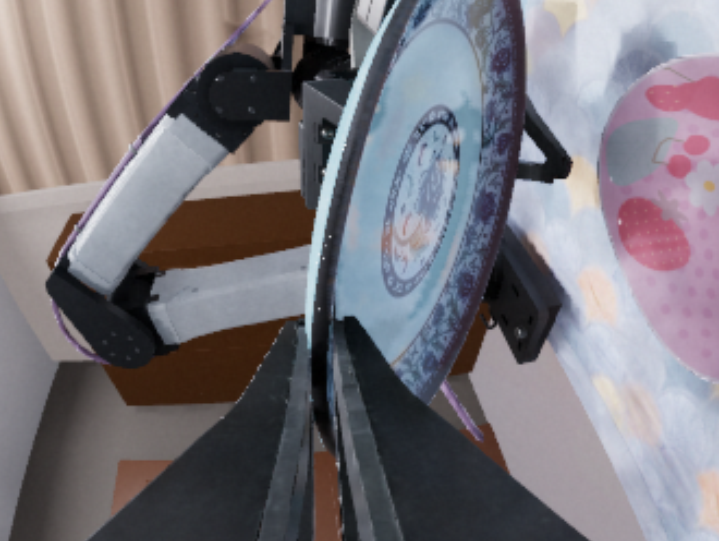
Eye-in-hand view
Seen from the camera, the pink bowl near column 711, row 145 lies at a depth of 17.3 centimetres.
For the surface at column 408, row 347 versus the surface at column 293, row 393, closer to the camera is the surface at column 293, row 393.
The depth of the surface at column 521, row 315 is 38.6 centimetres.
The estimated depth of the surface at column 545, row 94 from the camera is 36.3 centimetres.
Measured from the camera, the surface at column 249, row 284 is 38.4 centimetres away.
